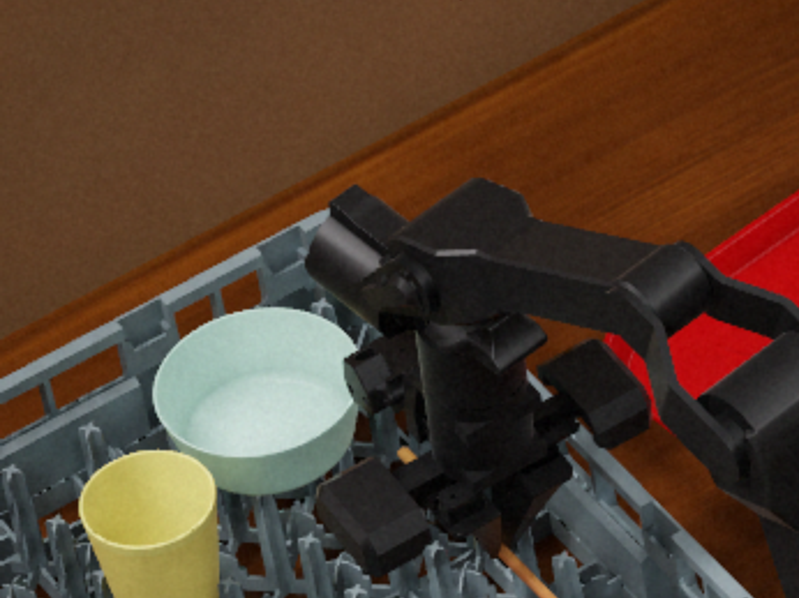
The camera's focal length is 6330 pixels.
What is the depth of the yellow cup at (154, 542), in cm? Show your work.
Actual span ≈ 7.0 cm
Opposite edges: (92, 545), (219, 539)
Apparent span = √((219 − 92)² + (545 − 539)²) = 127 px
Distance from the camera = focal length × actual span ÷ apparent span = 6330 × 7.0 ÷ 127 = 348.9 cm
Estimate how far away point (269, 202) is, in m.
3.896
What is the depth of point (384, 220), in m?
3.401
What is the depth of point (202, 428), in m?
3.627
